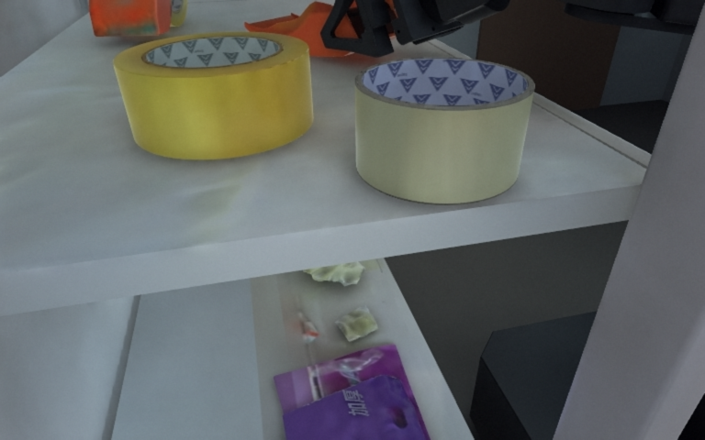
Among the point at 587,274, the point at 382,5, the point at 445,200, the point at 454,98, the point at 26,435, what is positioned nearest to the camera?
the point at 445,200

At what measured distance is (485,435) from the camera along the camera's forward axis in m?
1.069

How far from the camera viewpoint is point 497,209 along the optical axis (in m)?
0.214

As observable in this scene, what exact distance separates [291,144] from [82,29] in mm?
468

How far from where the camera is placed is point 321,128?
0.963ft

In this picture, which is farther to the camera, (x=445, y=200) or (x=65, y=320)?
(x=65, y=320)

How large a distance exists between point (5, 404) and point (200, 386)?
0.860 ft

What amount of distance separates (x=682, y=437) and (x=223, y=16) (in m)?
1.044

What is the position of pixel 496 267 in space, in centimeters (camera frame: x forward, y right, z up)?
(169.5, 51.3, -16.9)

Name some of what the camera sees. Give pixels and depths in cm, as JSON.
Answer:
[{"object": "yellow tape roll", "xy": [232, 99], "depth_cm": 24.3}, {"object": "small crumpled scrap", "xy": [352, 321], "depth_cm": 71.3}]

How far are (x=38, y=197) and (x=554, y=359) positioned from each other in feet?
3.405

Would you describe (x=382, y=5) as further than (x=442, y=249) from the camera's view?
No

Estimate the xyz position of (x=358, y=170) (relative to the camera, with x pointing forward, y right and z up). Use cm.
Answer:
(23.9, 0.3, 2.5)

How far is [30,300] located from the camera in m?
0.185

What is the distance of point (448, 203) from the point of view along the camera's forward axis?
0.695 feet

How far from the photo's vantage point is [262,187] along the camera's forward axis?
23.0cm

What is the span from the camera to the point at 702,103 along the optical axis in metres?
0.186

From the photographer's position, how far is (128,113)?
0.878 ft
